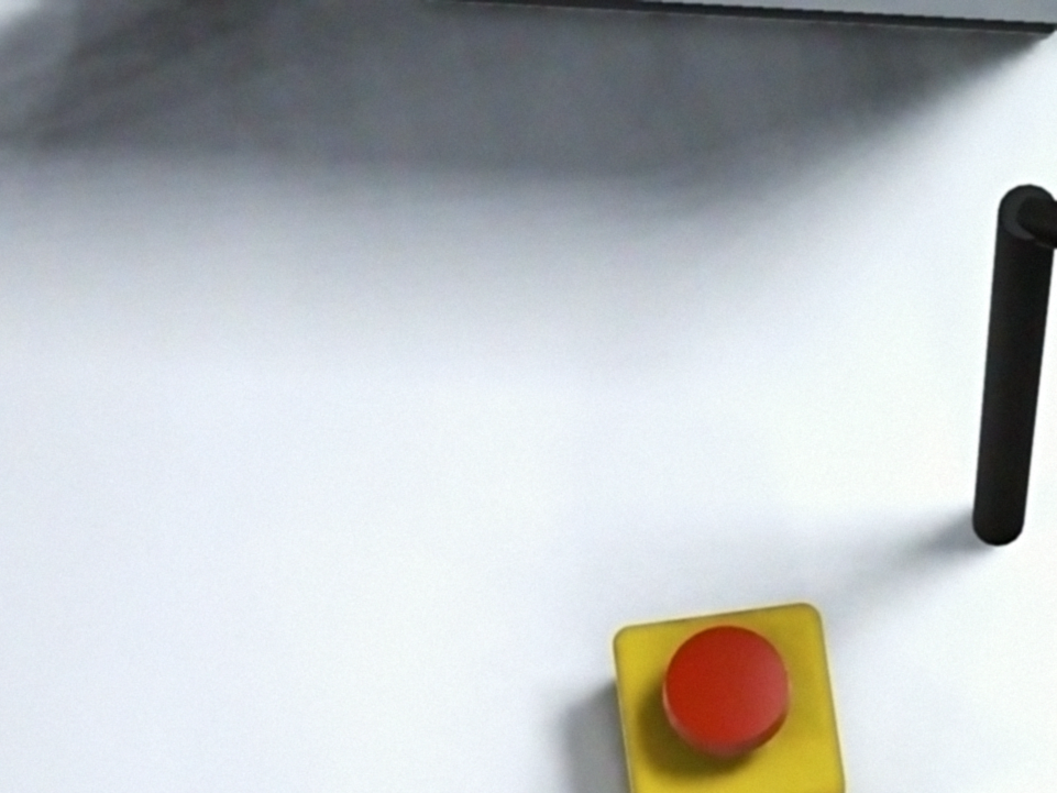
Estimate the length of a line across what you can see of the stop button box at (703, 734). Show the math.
True span ~ 7.0 cm
Endpoints: (626, 745), (835, 717)
Apparent span = sqrt((835 - 626)**2 + (745 - 717)**2) = 211 px
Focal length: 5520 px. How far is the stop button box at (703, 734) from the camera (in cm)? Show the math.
Distance from the camera = focal length * true span / apparent span = 5520 * 7.0 / 211 = 183.1 cm
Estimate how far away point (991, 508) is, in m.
1.852
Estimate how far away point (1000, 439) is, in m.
1.785
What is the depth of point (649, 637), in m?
1.831
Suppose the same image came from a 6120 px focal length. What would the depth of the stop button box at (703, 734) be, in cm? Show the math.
Distance from the camera = focal length * true span / apparent span = 6120 * 7.0 / 211 = 203.0 cm
